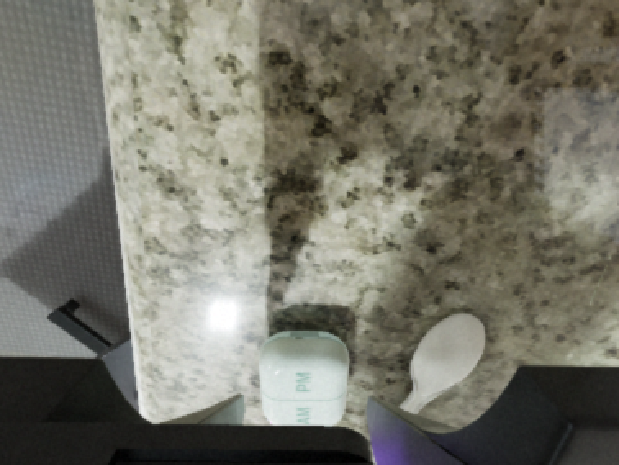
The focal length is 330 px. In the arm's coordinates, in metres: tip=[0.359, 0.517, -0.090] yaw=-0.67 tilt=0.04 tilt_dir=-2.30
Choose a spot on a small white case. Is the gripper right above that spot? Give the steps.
Small white case: at (310, 390)
Going straight down, the gripper lands at: (306, 387)
Error right in the picture ≈ 0.002 m
Error up in the picture ≈ -0.002 m
Picture right, in the arm's axes = (cos(yaw), sin(yaw)) = (cos(-0.67), sin(-0.67)) = (0.784, -0.621)
Picture up, in the arm's axes = (-sin(yaw), cos(yaw)) = (0.621, 0.784)
Move = error right × picture right + error up × picture up = 0.002 × (0.784, -0.621) + (-0.002) × (0.621, 0.784) = (0.000, -0.003) m
Goal = tip + move = (0.359, 0.517) + (0.000, -0.003) = (0.359, 0.514) m
Distance to move = √(0.000² + (-0.003)²) = 0.003 m
Lined up (within 0.02 m)? 0.003 < 0.02, so yes
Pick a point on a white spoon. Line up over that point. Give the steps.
White spoon: at (447, 343)
Going straight down, the gripper lands at: (306, 387)
Error right in the picture ≈ 0.070 m
Error up in the picture ≈ 0.018 m
Picture right, in the arm's axes = (cos(yaw), sin(yaw)) = (cos(-0.67), sin(-0.67)) = (0.784, -0.621)
Picture up, in the arm's axes = (-sin(yaw), cos(yaw)) = (0.621, 0.784)
Move = error right × picture right + error up × picture up = 0.070 × (0.784, -0.621) + 0.018 × (0.621, 0.784) = (0.066, -0.029) m
Goal = tip + move = (0.359, 0.517) + (0.066, -0.029) = (0.425, 0.488) m
Distance to move = √(0.066² + (-0.029)²) = 0.072 m
Lined up to begin with (within 0.02 m)? 0.072 ≥ 0.02, so no
